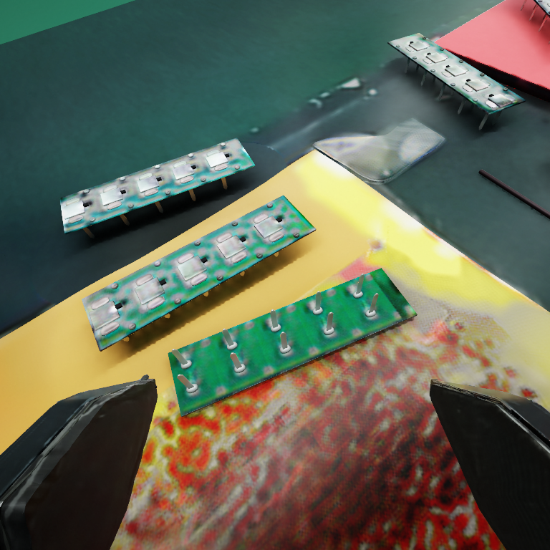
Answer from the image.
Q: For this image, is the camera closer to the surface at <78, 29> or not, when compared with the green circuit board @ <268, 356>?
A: nope
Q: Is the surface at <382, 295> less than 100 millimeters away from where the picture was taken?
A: nope
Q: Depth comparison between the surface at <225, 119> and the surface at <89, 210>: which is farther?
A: surface at <225, 119>
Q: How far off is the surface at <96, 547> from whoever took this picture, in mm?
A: 60
